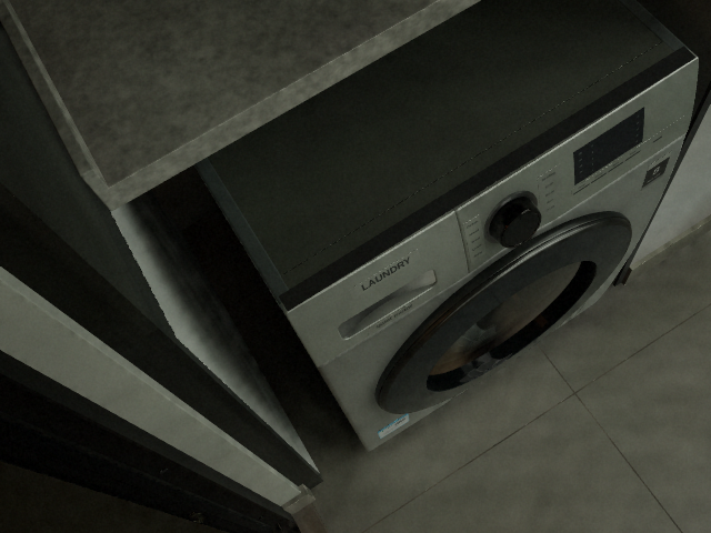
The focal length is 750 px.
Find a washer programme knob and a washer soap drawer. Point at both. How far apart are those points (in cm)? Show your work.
Washer programme knob: at (510, 234), depth ≈ 91.6 cm
Washer soap drawer: at (343, 311), depth ≈ 89.5 cm
Difference in the image plane ≈ 22.2 cm
Depth difference = 91.6 - 89.5 = 2.1 cm
Distance = sqrt(difference in the image plane^2 + depth difference^2) = sqrt(22.2^2 + 2.1^2) = 22.3 cm
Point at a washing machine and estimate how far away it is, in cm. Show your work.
Location: (544, 283)
Opposite edges: (378, 405), (627, 218)
Size in the image = sqrt((627 - 378)^2 + (405 - 218)^2) = 311 px
True size ≈ 45.9 cm
Distance from the camera = focal length * true size / size in the image = 750 * 45.9 / 311 = 110.7 cm
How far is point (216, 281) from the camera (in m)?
1.822
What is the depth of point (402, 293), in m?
0.957
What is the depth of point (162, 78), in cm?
87.5
